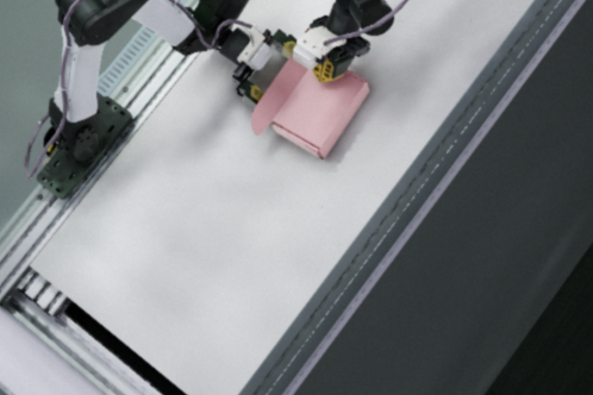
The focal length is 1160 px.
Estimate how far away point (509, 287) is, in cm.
148.8
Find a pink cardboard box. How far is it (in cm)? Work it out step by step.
Pixel: (306, 99)
Opposite edges: (272, 81), (344, 129)
Span in pixels = √((344 − 272)² + (129 − 81)²) = 87 px
Physical span ≈ 14.8 cm
Distance from the camera = focal length × physical span ÷ span in pixels = 1160 × 14.8 ÷ 87 = 197.3 cm
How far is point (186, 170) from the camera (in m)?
2.053
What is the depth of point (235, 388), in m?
1.887
